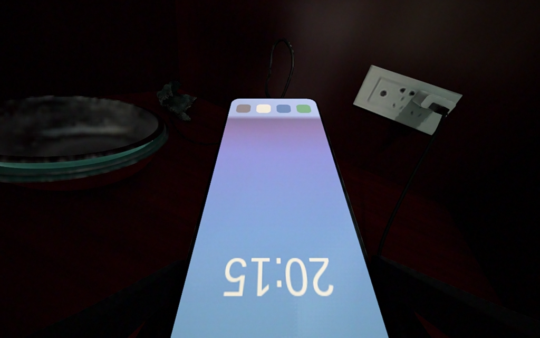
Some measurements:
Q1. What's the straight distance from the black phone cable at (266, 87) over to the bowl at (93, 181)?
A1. Around 21.0 centimeters

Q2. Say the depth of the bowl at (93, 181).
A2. Around 18.3 centimeters

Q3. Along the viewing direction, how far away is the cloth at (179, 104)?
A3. Around 41.2 centimeters

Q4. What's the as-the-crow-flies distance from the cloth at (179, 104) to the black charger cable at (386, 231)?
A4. Around 48.1 centimeters

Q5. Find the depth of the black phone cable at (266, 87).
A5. Around 16.9 centimeters

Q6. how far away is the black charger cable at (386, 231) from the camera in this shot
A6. Around 21.5 centimeters

